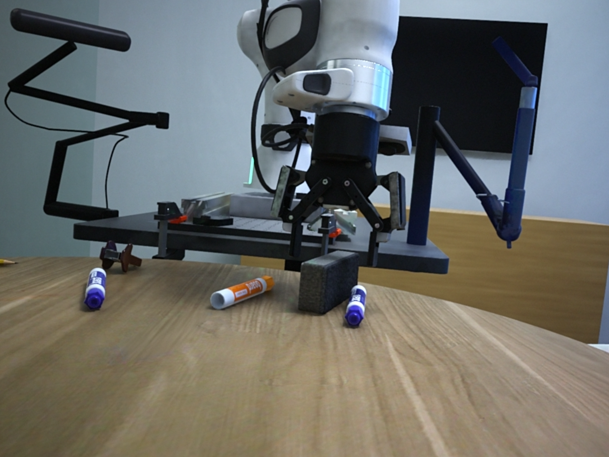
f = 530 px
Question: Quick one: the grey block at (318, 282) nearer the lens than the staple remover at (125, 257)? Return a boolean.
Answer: True

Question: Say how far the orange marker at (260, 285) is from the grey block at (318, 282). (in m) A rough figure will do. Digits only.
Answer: 0.09

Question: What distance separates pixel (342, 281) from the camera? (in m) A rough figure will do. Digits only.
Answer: 0.58

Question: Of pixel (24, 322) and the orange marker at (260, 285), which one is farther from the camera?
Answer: orange marker at (260, 285)

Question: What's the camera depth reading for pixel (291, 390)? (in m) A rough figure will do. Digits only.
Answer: 0.34

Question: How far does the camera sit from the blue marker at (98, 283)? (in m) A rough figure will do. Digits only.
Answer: 0.52

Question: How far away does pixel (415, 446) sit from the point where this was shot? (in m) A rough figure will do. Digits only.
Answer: 0.28

